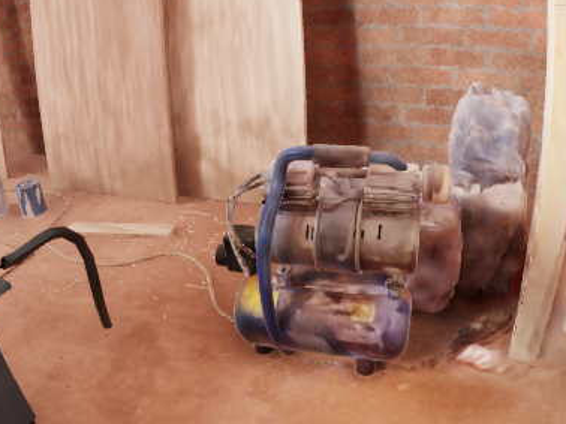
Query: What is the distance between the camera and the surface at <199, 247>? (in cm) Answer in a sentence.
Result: I'd estimate 138.0 cm.
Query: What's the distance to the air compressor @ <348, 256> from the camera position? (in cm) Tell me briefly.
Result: 75.9 cm, roughly.
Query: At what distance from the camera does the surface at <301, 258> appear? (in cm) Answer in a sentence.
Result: It's about 79.6 cm away.
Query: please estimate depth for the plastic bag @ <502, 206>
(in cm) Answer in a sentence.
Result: The depth is 88.1 cm.
